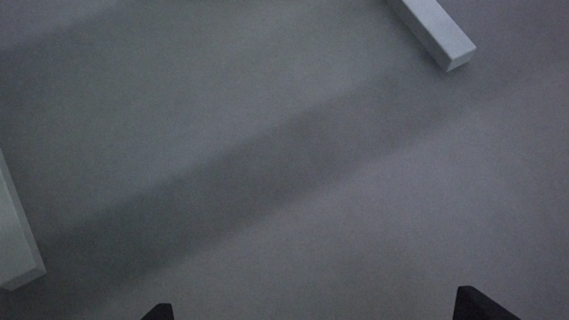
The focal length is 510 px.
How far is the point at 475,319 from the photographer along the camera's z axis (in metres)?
0.099

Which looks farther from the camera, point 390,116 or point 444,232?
point 390,116

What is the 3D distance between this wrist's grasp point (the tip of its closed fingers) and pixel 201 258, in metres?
0.597

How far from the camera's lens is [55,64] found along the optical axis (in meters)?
0.815

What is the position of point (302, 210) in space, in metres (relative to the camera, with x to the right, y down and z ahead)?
(0.026, 0.071, 0.722)

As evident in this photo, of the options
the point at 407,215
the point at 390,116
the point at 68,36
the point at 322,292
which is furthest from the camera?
the point at 68,36

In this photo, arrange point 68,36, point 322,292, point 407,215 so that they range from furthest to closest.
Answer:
point 68,36 → point 407,215 → point 322,292

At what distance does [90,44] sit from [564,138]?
76.5 cm

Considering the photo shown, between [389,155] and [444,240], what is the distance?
0.476ft

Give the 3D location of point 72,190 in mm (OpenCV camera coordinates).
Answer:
(-303, 43, 728)

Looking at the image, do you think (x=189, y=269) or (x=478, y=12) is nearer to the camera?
(x=189, y=269)

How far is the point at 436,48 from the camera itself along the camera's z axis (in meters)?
0.812

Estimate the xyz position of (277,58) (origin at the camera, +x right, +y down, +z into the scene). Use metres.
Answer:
(-0.011, -0.166, 0.829)

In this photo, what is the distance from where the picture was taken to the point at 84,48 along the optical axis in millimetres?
829

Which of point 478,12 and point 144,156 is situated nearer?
point 144,156

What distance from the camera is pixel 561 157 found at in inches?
30.10

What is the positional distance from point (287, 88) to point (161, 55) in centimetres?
21.3

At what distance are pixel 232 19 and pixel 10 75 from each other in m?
0.365

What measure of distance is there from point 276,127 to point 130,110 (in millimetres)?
226

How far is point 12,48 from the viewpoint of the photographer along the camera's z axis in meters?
0.827

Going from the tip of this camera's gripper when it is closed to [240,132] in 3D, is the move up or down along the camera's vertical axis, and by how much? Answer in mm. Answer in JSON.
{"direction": "up", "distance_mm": 76}

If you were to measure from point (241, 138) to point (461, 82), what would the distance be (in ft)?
1.194

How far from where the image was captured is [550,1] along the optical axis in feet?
2.919

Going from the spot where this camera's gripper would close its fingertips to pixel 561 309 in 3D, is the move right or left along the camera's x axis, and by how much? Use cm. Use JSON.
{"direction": "right", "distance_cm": 36.0}

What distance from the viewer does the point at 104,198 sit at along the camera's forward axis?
724 mm

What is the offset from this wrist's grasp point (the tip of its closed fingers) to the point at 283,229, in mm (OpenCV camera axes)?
(-8, 62, 596)

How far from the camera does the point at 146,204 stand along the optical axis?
2.366 feet
